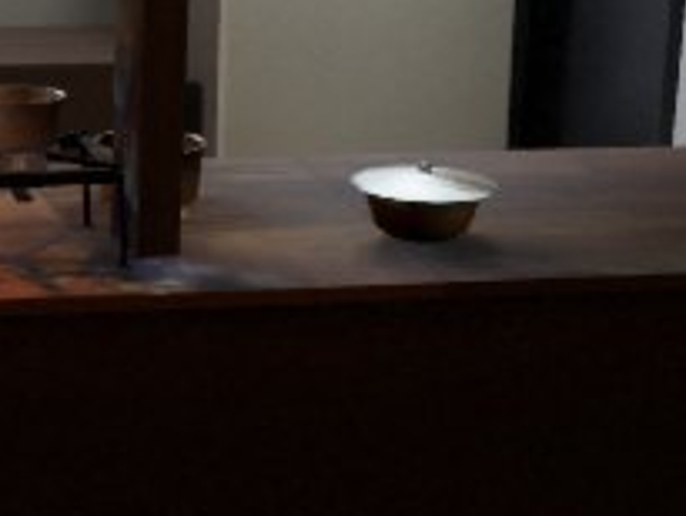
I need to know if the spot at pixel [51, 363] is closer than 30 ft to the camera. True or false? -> True.
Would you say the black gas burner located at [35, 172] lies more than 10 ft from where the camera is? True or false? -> True.
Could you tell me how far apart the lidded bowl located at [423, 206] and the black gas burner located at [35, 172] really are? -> Close to 2.4 ft.
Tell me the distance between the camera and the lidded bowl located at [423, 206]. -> Close to 14.4 ft.
